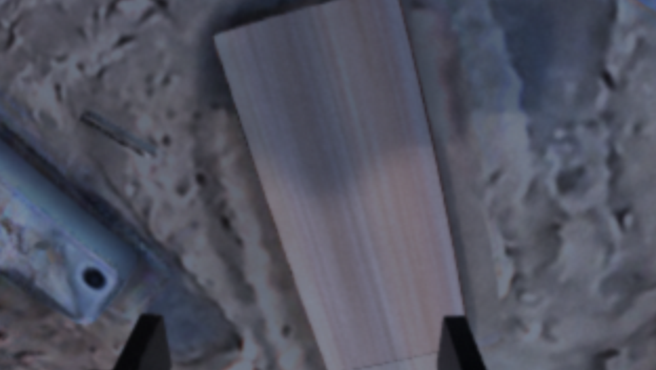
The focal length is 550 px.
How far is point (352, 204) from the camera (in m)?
0.235
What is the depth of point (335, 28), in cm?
20.7
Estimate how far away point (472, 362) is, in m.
0.137
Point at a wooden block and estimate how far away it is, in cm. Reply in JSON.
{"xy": [326, 72], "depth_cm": 21.3}
